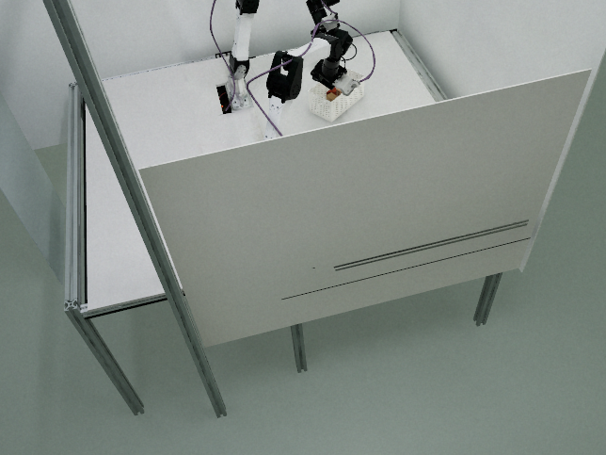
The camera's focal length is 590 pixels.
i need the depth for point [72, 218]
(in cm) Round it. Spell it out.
two hundred three centimetres
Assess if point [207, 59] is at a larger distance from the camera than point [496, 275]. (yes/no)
yes
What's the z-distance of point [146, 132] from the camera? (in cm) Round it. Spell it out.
two hundred thirty-one centimetres
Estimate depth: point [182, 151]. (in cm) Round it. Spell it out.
two hundred twenty-two centimetres
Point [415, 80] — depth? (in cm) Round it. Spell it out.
two hundred forty-two centimetres
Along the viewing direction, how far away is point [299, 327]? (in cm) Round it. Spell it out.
two hundred seventeen centimetres
